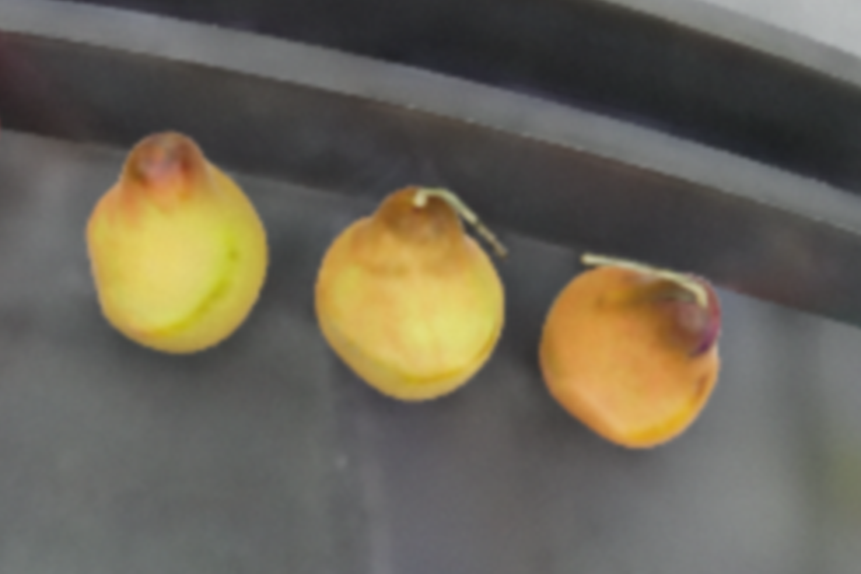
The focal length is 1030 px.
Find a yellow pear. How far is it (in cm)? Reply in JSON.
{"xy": [180, 288], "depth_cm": 39.3}
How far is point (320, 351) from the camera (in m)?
0.45
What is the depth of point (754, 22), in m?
0.49
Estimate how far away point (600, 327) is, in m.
0.40
